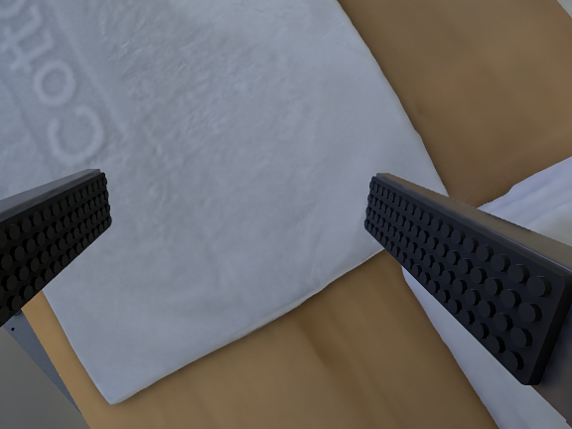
In the wrist camera frame, the gripper points at the surface at 215,206 by going down.
To bring the fingertips to the surface at 232,291, the gripper must move 0.7 centimetres to the left, 12.0 centimetres down and 11.4 centimetres forward.
For the fingers to line up with the surface at 215,206, the hand should shift 2.2 centimetres to the left.
